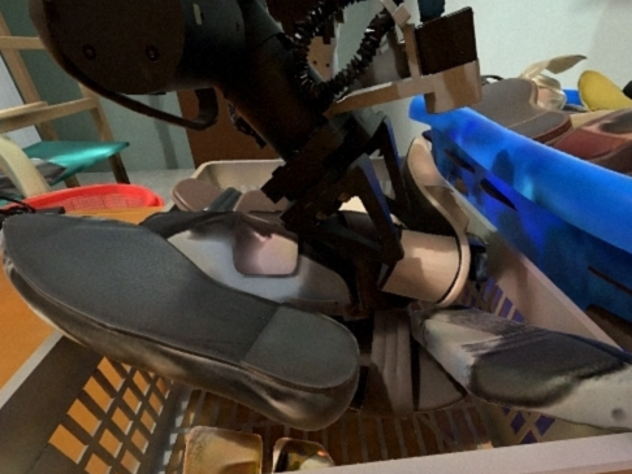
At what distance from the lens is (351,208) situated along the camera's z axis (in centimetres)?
44.2

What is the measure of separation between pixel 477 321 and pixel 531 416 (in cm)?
8.0

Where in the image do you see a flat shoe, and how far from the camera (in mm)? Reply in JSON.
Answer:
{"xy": [597, 391], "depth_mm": 126}

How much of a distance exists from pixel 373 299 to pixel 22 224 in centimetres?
24.4

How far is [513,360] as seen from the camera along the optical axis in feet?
0.53

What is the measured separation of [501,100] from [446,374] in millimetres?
328

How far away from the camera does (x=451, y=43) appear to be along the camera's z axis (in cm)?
16.6

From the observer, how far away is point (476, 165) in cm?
34.9

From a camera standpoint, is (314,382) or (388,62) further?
(388,62)

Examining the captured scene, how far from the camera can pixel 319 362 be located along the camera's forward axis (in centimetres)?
17.5

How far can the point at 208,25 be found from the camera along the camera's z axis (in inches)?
5.71

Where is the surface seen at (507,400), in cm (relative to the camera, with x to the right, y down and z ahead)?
(10.0, 8.5, 15.2)

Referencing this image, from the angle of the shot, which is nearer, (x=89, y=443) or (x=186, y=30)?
(x=186, y=30)

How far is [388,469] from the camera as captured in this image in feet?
0.40

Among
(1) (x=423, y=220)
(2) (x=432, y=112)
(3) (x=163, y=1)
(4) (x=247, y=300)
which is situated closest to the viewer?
(3) (x=163, y=1)

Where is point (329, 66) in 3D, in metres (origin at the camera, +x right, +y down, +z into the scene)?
(0.026, -0.236, 0.468)

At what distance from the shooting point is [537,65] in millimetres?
461

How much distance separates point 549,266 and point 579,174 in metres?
0.10
